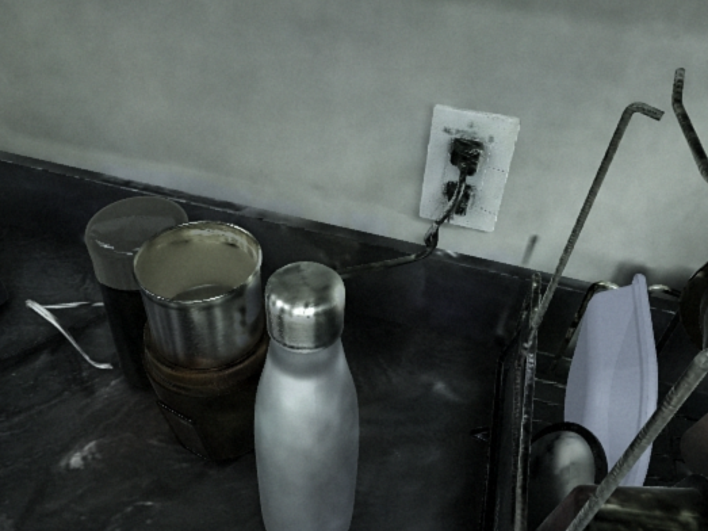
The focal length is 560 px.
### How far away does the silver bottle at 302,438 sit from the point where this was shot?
320mm

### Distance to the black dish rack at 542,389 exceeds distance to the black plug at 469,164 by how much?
80mm

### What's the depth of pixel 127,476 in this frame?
476mm

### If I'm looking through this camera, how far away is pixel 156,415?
522mm

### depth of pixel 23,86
600mm

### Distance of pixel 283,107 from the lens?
523mm

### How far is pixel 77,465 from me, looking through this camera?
481mm

